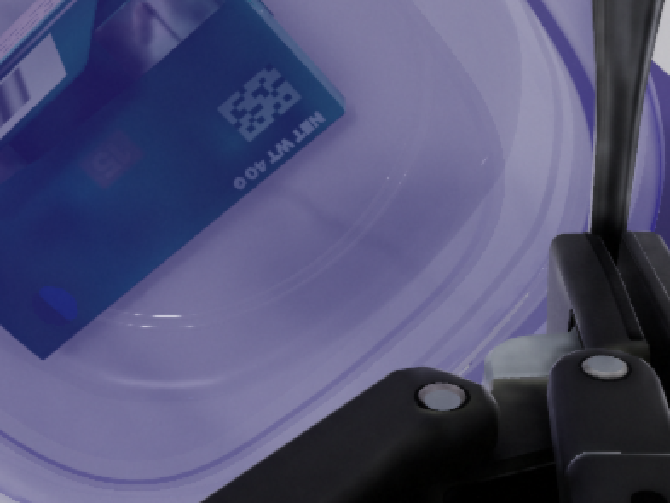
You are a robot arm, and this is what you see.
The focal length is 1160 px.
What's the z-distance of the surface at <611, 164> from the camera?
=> 15.6 cm.
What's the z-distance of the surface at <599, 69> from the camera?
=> 15.2 cm.
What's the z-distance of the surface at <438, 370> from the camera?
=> 12.3 cm.
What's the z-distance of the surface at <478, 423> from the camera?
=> 11.4 cm.
